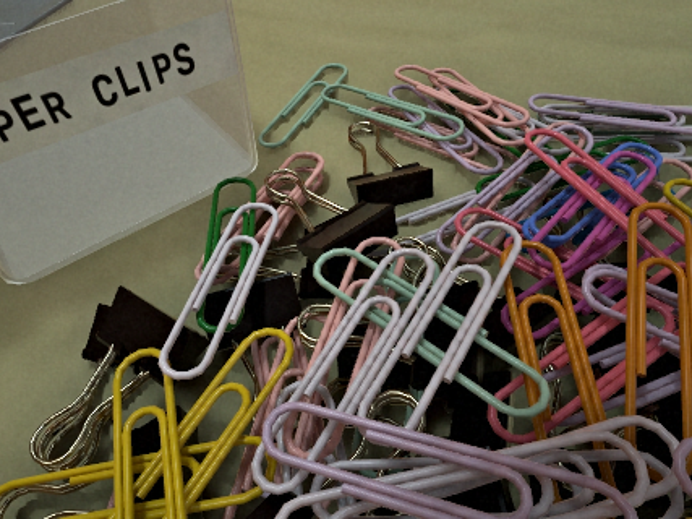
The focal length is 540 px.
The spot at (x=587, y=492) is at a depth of 7.1 cm.
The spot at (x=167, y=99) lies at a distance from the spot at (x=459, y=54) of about 11.2 cm.
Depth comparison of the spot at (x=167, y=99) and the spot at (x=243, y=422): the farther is the spot at (x=167, y=99).
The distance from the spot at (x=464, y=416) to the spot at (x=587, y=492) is 2.7 cm.
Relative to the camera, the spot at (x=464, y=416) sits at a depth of 9.6 cm.
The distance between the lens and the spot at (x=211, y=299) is 10.9 cm.
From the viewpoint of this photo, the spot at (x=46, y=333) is 11.8 cm away.
